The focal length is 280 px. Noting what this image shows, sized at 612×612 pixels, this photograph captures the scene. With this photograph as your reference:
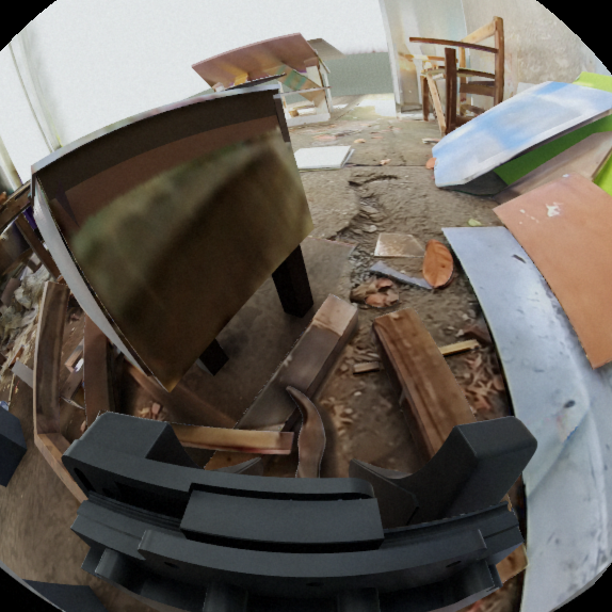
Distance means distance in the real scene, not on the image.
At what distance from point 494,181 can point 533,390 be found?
0.848 m

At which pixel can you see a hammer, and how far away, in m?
(204, 436), 0.269 m

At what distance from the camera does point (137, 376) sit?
0.429 meters

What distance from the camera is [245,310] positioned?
513 millimetres

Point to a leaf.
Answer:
(434,253)

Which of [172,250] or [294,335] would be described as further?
[294,335]

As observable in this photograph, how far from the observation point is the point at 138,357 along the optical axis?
205mm

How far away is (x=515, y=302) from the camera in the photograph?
35.3 cm

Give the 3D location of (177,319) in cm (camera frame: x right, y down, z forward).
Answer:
(-11.6, 1.1, 23.0)

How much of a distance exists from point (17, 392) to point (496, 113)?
2.032m

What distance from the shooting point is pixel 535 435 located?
8.50 inches

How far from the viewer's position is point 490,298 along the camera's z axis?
37.2 cm

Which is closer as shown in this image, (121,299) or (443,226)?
(121,299)

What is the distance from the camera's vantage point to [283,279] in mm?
423

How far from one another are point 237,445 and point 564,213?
733 millimetres

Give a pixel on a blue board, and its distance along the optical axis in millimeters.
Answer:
(520, 132), 532 millimeters

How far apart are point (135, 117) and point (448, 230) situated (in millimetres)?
581

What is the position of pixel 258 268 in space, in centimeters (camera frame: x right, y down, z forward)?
(-5.4, -4.3, 30.8)

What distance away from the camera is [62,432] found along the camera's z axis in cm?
35.7

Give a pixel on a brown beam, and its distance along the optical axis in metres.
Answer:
[415, 368], 0.296 metres

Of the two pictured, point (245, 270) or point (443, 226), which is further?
point (443, 226)

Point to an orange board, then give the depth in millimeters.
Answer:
(553, 213), 405 millimeters
